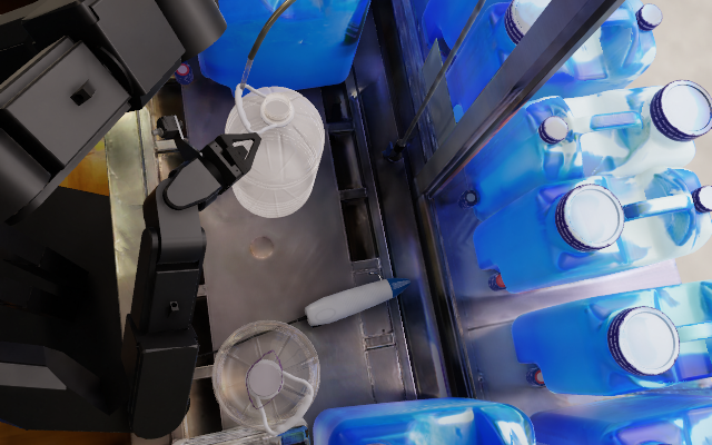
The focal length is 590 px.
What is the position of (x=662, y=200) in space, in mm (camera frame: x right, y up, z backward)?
(551, 39, -1060)

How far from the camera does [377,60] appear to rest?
1.504 metres

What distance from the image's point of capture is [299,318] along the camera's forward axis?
4.230ft

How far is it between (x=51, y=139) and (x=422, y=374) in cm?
102.8

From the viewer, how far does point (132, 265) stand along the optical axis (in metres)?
1.289

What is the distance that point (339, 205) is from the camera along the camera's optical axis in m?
1.395

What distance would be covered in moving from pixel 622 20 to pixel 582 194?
0.389 meters

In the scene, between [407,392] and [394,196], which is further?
[394,196]

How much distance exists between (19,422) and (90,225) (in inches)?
40.50

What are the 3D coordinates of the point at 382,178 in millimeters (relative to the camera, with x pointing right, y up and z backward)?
(63, 106, -1426)

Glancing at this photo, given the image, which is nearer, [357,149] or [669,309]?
[669,309]

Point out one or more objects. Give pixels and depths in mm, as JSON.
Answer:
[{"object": "large water bottle", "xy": [263, 196], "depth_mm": 1180}]

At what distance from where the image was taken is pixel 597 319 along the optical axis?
1.040 meters

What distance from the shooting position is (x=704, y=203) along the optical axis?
3.563 feet

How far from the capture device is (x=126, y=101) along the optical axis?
0.526 m

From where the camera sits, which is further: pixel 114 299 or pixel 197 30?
pixel 114 299

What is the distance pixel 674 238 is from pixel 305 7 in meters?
0.829

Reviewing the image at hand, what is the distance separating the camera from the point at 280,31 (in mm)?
1156
